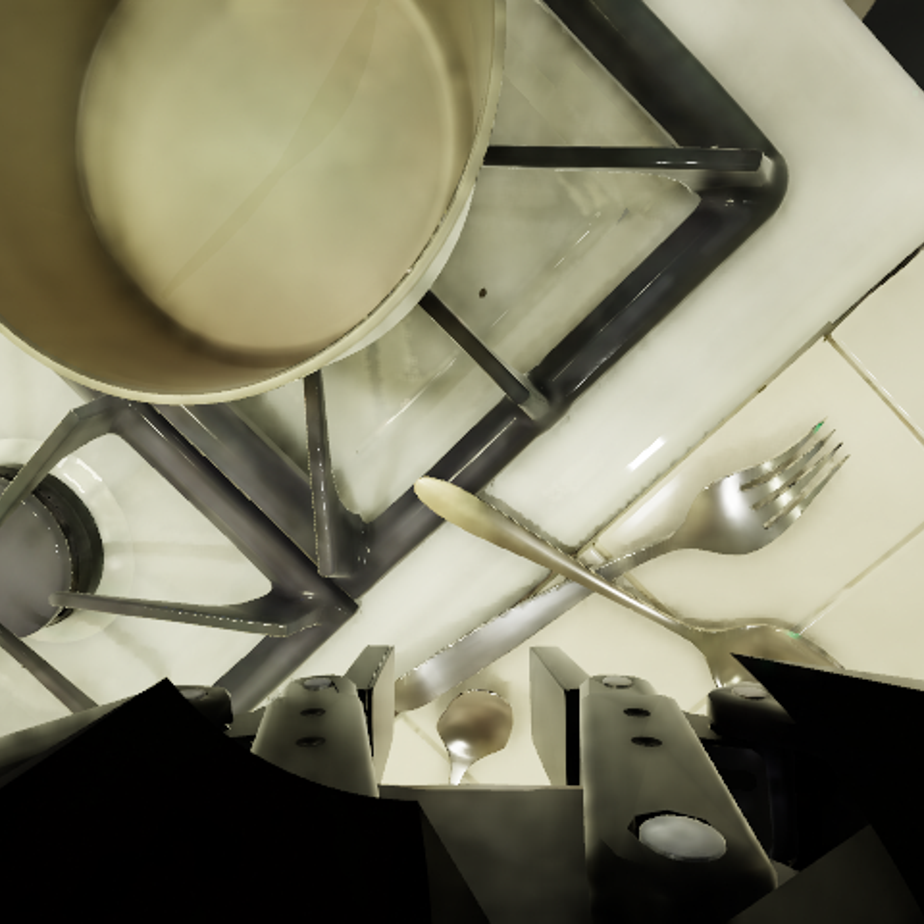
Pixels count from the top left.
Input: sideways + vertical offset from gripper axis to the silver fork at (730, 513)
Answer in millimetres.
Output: 96 millimeters to the right, 42 millimeters up.
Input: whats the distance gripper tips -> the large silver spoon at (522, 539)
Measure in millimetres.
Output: 98 millimeters.
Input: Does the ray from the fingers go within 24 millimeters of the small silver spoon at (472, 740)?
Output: No.
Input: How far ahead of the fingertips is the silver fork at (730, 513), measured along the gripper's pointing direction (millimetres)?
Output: 68 millimeters.
